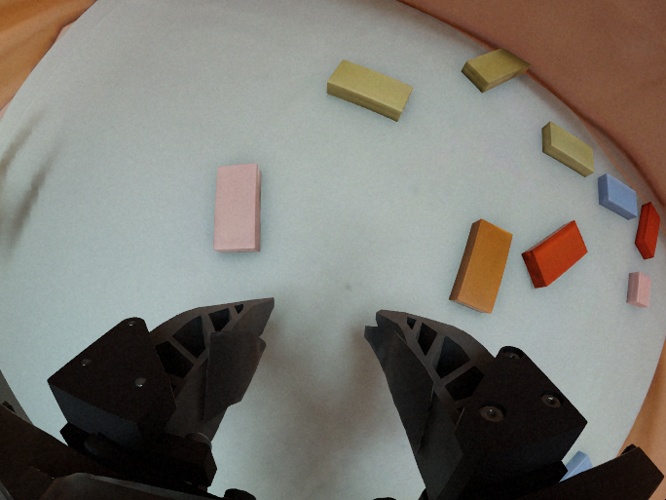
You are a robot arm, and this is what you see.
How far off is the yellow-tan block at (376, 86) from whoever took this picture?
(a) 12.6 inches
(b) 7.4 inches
(b) 7.4 inches
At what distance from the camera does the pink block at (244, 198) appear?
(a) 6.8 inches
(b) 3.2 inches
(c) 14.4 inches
(a) 6.8 inches
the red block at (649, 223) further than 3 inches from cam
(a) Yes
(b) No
(a) Yes
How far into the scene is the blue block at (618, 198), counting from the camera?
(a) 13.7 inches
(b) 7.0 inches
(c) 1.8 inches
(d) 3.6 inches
(b) 7.0 inches
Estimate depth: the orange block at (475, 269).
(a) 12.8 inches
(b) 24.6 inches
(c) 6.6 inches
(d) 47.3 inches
(c) 6.6 inches
